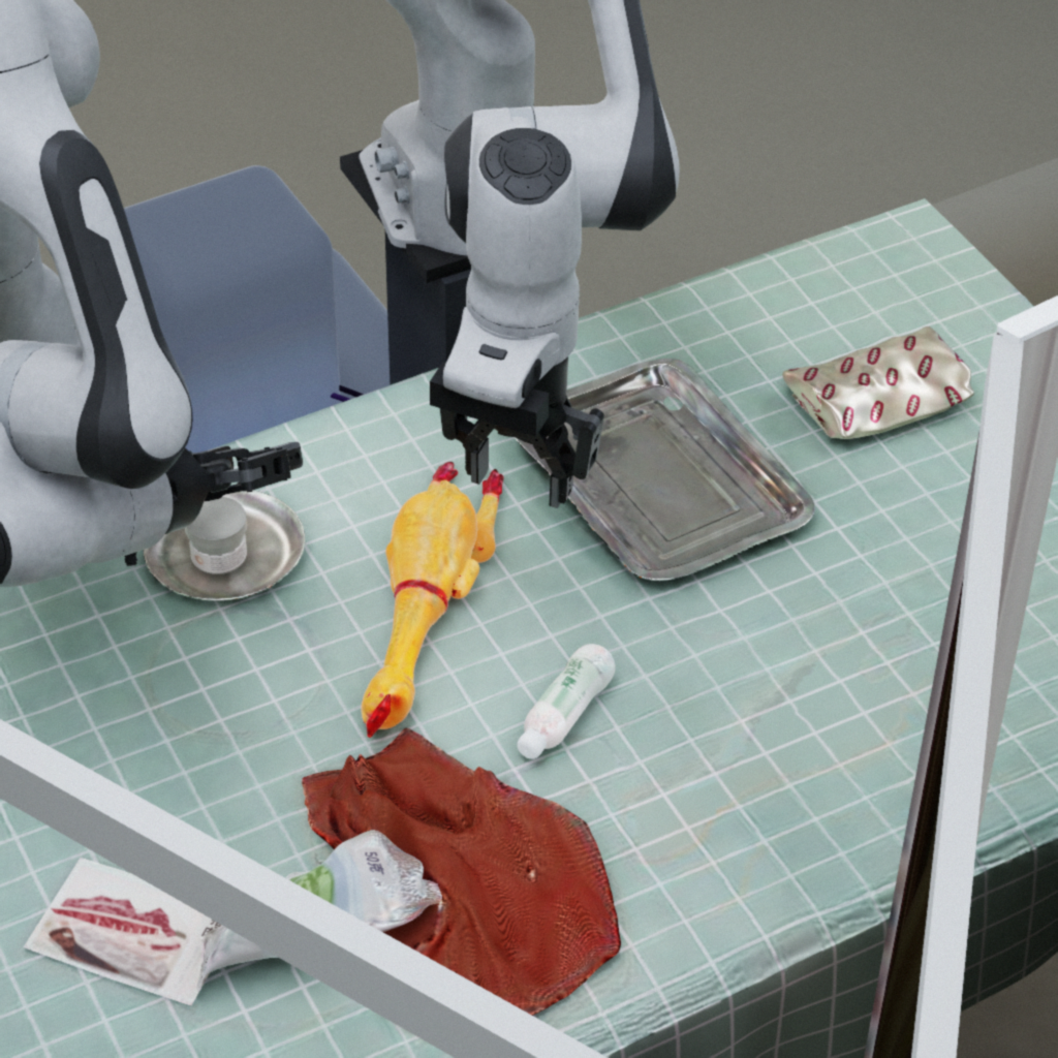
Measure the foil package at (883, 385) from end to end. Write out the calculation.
Actual size ≈ 15.6 cm
Opposite edges: (805, 410), (963, 361)
Size in pixels = sqrt((963 - 805)^2 + (410 - 361)^2) = 165 px
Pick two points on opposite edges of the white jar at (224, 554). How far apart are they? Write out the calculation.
Actual size ≈ 4.8 cm
Opposite edges: (191, 558), (246, 553)
Size in pixels = sqrt((246 - 191)^2 + (558 - 553)^2) = 55 px
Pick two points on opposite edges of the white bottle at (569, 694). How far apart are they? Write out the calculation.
Actual size ≈ 3.4 cm
Opposite edges: (553, 681), (585, 707)
Size in pixels = sqrt((585 - 553)^2 + (707 - 681)^2) = 41 px
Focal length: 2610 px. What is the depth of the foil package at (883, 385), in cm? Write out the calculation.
Distance from the camera = focal length * actual size / size in pixels = 2610 * 15.6 / 165 = 246.8 cm
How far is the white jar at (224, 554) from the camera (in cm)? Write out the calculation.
Distance from the camera = focal length * actual size / size in pixels = 2610 * 4.8 / 55 = 227.8 cm
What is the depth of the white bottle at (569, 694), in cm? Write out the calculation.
Distance from the camera = focal length * actual size / size in pixels = 2610 * 3.4 / 41 = 216.4 cm
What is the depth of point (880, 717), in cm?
215.4
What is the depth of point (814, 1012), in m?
2.040
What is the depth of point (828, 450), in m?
2.377
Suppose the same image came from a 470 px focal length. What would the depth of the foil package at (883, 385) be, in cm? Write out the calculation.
Distance from the camera = focal length * actual size / size in pixels = 470 * 15.6 / 165 = 44.4 cm
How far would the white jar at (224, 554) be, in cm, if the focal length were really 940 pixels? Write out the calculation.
Distance from the camera = focal length * actual size / size in pixels = 940 * 4.8 / 55 = 82.0 cm
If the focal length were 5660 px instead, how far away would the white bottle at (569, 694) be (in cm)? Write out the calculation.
Distance from the camera = focal length * actual size / size in pixels = 5660 * 3.4 / 41 = 469.4 cm
